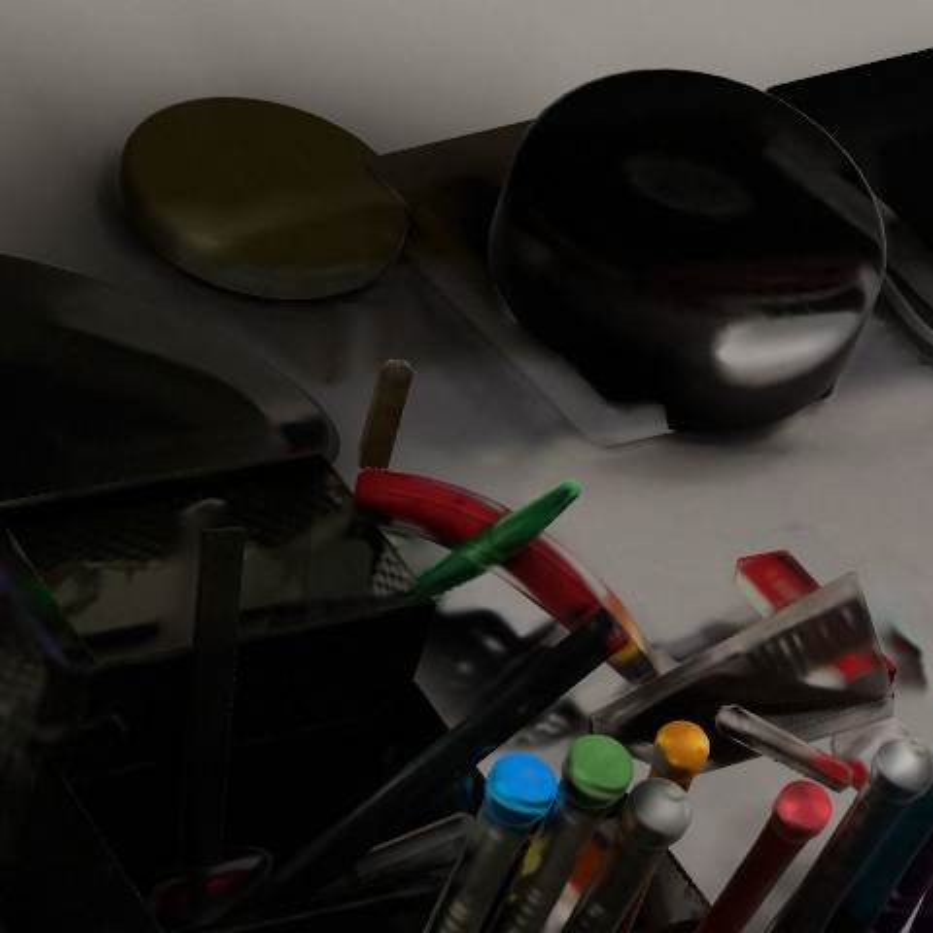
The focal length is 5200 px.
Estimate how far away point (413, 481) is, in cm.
108.5
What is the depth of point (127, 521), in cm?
109.3
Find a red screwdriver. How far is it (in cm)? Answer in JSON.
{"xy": [759, 869], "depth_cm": 103.0}
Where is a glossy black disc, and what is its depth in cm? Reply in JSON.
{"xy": [615, 224], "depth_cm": 131.8}
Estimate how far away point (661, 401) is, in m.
1.31
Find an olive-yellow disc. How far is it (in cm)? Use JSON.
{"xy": [257, 189], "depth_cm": 133.5}
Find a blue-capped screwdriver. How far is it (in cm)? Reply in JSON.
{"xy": [477, 885], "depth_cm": 101.1}
